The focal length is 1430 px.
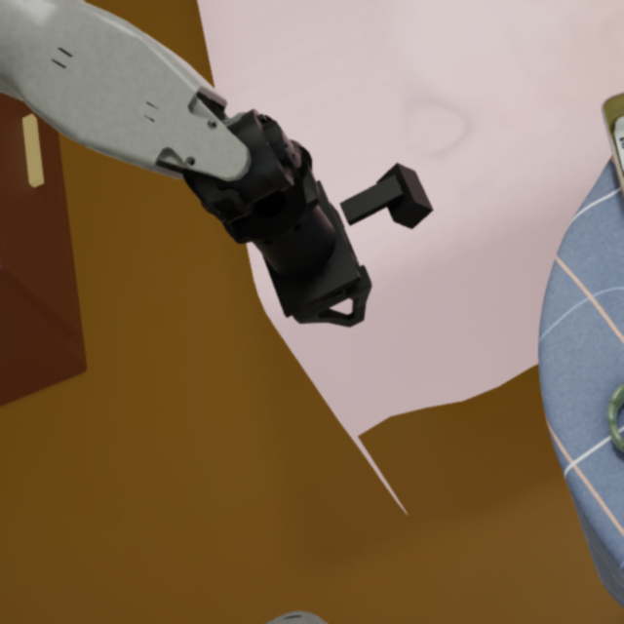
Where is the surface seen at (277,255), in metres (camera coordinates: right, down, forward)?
(-0.026, -0.042, 1.083)

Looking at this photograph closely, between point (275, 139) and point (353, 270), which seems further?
point (353, 270)

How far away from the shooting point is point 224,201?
101.1cm

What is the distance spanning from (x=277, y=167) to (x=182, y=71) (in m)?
0.092

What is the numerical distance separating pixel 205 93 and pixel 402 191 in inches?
7.08

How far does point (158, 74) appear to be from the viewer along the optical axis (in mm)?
988

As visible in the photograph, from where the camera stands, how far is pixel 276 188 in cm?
101.8

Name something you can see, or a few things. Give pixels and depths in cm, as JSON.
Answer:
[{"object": "green jade bracelet", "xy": [619, 390], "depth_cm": 112.9}, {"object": "pink tin box", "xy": [610, 106], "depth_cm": 123.5}]

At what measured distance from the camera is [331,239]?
1105 millimetres

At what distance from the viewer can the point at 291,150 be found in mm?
1016

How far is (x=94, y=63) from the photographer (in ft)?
3.267

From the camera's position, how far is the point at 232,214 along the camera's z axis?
1023 mm

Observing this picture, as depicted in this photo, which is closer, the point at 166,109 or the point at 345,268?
the point at 166,109

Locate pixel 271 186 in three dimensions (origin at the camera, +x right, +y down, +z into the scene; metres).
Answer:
(-0.029, -0.089, 1.011)

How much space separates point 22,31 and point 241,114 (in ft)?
0.548

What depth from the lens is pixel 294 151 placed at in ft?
3.368

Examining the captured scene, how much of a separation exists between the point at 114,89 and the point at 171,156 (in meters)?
0.061
